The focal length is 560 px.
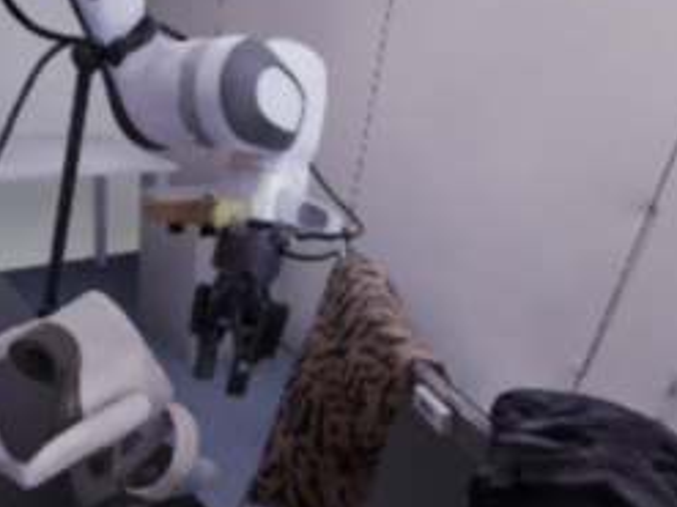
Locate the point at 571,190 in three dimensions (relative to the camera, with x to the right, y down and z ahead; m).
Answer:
(0.633, -0.162, 1.733)

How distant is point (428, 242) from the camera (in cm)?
205.9

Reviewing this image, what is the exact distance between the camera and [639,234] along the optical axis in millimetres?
1631

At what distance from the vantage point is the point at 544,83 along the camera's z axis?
5.753 feet

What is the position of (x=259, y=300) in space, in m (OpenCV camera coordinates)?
(-0.082, 0.048, 0.538)

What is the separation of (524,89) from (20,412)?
1606mm

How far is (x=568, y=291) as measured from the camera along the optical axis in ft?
5.790

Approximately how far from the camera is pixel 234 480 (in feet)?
5.711

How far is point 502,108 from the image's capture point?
1838 mm

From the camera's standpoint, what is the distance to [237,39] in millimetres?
488

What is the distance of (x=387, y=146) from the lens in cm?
212.7

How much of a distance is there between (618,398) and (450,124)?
0.972 m
